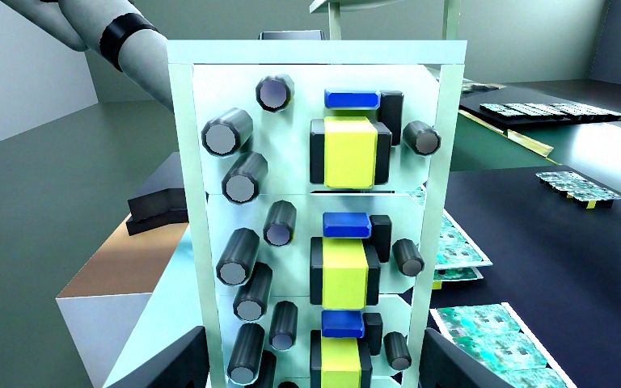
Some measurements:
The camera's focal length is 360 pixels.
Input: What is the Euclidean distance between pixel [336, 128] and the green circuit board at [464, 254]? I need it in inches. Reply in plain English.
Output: That's roughly 11.7 in.
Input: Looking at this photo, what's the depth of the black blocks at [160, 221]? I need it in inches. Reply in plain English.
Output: 36.3 in from the camera.
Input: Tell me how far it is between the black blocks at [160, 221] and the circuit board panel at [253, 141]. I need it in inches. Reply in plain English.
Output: I get 36.2 in.
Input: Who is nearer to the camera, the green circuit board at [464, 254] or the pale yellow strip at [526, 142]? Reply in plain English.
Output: Should be the green circuit board.
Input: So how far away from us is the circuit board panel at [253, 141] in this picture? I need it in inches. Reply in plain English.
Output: Estimated at 3.3 in.
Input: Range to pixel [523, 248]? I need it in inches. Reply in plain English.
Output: The depth is 15.2 in.
